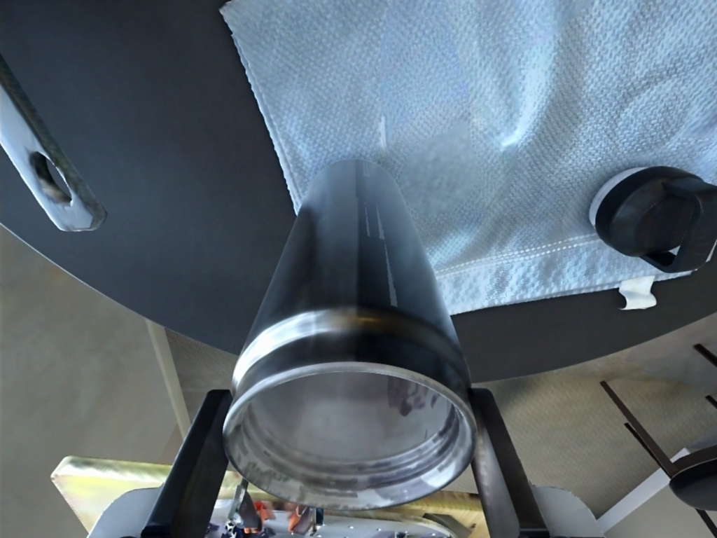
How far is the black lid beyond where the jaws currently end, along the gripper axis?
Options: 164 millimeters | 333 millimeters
164 millimeters
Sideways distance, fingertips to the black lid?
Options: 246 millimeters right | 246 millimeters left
246 millimeters right
